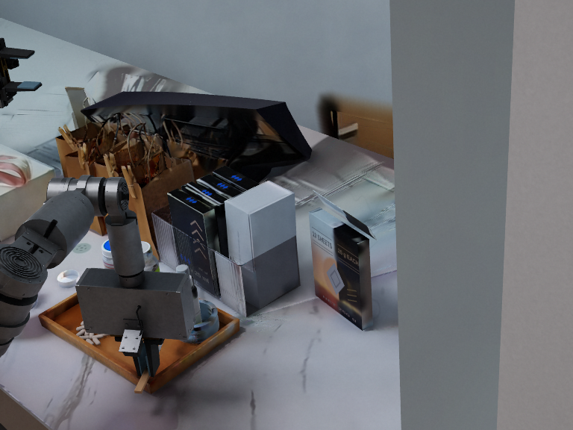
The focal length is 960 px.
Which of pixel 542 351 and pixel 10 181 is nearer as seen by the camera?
pixel 542 351

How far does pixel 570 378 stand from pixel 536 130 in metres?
0.17

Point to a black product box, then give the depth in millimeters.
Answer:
[189, 213], 1573 millimeters

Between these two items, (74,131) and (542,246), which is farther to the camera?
(74,131)

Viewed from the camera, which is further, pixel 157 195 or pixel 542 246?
pixel 157 195

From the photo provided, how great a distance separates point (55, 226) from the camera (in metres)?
1.09

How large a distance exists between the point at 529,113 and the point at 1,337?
2.224 feet

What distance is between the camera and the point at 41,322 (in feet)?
5.20

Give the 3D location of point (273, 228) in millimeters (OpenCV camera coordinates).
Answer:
(-21, 21, 1538)

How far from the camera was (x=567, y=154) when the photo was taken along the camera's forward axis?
0.54m

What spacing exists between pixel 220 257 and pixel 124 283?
0.899 ft

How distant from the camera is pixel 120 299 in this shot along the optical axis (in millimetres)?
1315

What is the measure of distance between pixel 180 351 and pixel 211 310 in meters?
0.08

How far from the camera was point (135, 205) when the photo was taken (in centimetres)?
170.4

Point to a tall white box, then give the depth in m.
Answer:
(268, 213), 1.519 m

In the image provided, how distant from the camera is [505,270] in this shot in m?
0.61

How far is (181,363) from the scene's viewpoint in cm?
145.3

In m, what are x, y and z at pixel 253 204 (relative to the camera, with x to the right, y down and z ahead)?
(-0.053, -0.016, 1.518)

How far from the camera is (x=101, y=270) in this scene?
1.34 metres

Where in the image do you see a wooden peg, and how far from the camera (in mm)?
(129, 177), 1672 mm
